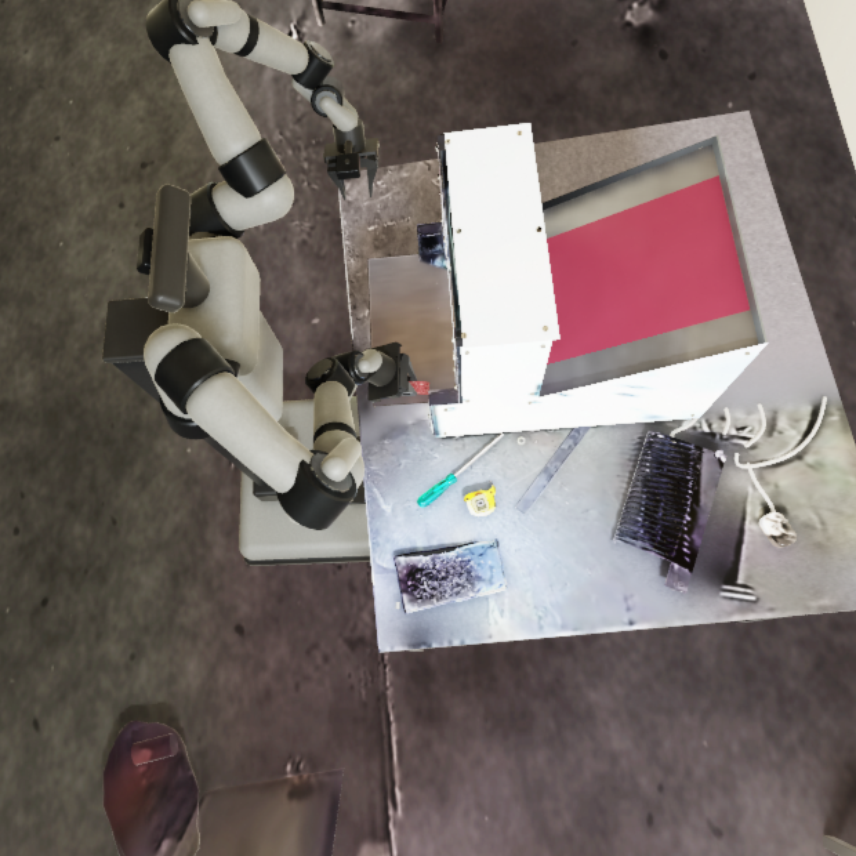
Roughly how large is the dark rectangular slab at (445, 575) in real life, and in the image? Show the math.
Real size ~ 20.3 cm
Opposite edges: (399, 584), (502, 564)
Size in pixels = sqrt((502 - 399)**2 + (584 - 564)**2) = 105 px
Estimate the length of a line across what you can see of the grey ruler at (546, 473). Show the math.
Real size ~ 21.5 cm
Opposite edges: (520, 510), (582, 426)
Size in pixels = sqrt((582 - 520)**2 + (510 - 426)**2) = 104 px
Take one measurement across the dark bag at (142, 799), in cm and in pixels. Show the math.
Real size ~ 27.0 cm
Opposite edges: (102, 801), (198, 798)
Size in pixels = sqrt((198 - 102)**2 + (801 - 798)**2) = 96 px
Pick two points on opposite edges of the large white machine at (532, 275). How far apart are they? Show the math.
Real size ~ 68.5 cm
Opposite edges: (368, 288), (748, 260)
Size in pixels = sqrt((748 - 368)**2 + (288 - 260)**2) = 381 px
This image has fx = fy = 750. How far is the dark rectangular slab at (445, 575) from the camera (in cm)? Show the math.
Depth = focal length * real size / size in pixels = 750 * 20.3 / 105 = 145.0 cm
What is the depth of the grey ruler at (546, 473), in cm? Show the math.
Depth = focal length * real size / size in pixels = 750 * 21.5 / 104 = 155.0 cm
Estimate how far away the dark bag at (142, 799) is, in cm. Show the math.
Depth = focal length * real size / size in pixels = 750 * 27.0 / 96 = 210.9 cm
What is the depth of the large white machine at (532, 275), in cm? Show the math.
Depth = focal length * real size / size in pixels = 750 * 68.5 / 381 = 134.8 cm
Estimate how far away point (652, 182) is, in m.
1.34
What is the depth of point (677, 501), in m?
1.41
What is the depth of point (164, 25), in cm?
106.7
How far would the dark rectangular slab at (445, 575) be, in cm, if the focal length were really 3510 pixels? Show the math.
Depth = focal length * real size / size in pixels = 3510 * 20.3 / 105 = 678.6 cm
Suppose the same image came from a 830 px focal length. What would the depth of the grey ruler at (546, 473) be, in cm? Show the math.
Depth = focal length * real size / size in pixels = 830 * 21.5 / 104 = 171.6 cm
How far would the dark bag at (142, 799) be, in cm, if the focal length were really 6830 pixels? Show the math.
Depth = focal length * real size / size in pixels = 6830 * 27.0 / 96 = 1920.9 cm
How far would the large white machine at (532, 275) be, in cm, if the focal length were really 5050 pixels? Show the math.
Depth = focal length * real size / size in pixels = 5050 * 68.5 / 381 = 907.9 cm
